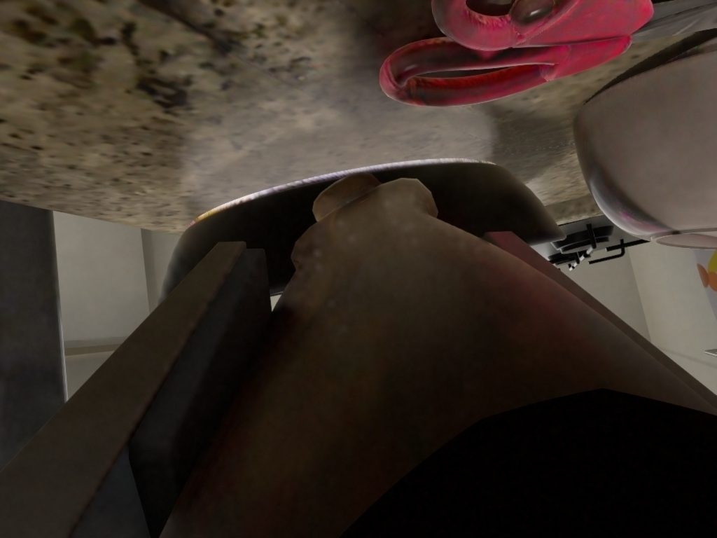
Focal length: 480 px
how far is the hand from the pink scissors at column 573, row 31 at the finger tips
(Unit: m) 0.124
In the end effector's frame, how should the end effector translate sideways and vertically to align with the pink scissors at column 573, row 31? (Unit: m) right by 0.066; up by 0.046
